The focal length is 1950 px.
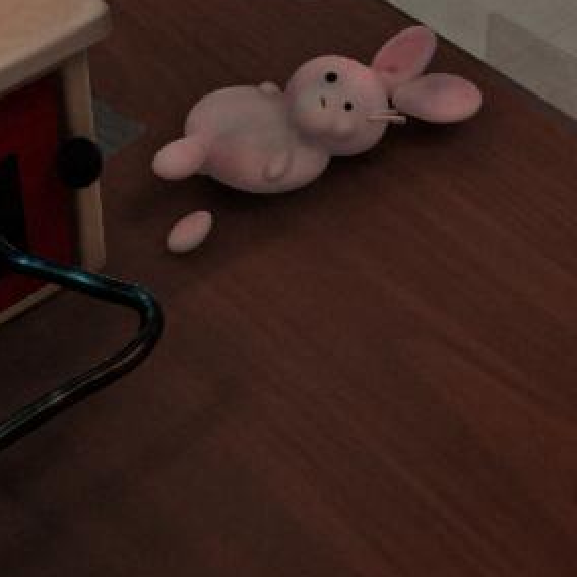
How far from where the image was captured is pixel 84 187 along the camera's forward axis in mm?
570

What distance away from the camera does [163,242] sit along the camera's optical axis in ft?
2.037

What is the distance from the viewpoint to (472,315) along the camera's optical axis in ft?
1.966

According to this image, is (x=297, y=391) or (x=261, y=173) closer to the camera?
(x=297, y=391)

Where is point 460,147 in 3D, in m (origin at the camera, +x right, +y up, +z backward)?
(0.058, 0.047, -0.653)

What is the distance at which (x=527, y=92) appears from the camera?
0.673m

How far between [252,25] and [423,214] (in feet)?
0.370

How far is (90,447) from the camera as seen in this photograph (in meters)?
0.563

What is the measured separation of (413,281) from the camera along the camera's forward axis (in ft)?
1.999

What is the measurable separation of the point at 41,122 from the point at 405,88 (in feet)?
0.464

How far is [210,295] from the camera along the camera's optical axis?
1.985 ft

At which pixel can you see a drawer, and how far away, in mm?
[3,204], 562 mm

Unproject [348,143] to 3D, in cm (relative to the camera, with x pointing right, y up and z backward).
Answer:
(2.0, 4.7, -63.5)

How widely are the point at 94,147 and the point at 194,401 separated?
8.0cm

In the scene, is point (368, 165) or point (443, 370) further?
point (368, 165)

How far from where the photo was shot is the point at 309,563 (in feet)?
1.754

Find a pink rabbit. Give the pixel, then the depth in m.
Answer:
(248, 153), 0.619 m

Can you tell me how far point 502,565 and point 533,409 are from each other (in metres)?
0.058

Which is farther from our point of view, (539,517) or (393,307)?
(393,307)
